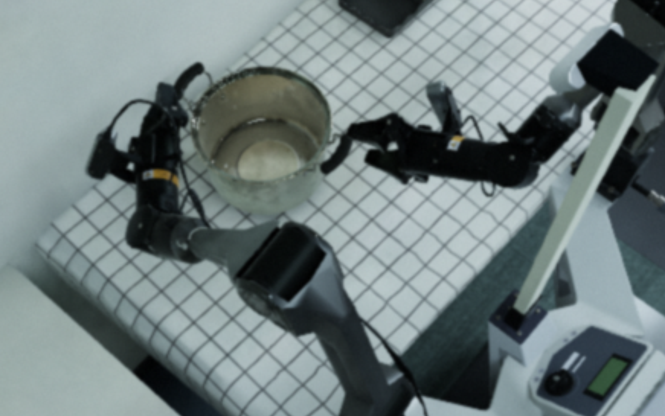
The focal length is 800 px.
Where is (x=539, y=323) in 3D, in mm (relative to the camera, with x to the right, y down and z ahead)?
(320, 180, 1230)

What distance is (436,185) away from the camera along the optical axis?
137.3 cm

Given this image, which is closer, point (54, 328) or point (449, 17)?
point (54, 328)

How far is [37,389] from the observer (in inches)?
47.33

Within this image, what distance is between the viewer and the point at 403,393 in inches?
39.89

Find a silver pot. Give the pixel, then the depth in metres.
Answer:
[261, 137], 1.422 metres

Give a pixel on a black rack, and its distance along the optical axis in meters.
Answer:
(380, 3), 1.569 meters

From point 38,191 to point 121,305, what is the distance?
0.223 meters

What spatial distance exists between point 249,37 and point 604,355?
83.5cm

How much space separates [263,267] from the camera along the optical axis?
2.703 ft

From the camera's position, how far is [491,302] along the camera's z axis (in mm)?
2071

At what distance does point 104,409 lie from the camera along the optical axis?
3.892ft

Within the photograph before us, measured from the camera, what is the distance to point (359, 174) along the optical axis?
138.3 cm

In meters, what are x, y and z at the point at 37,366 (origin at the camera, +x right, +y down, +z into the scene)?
(-0.459, 0.247, 1.220)

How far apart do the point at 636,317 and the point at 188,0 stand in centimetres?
89.3

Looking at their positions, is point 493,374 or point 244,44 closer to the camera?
point 493,374

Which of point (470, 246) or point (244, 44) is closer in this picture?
point (470, 246)

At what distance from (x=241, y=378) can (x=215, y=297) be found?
143 millimetres

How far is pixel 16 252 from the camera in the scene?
1.310 meters
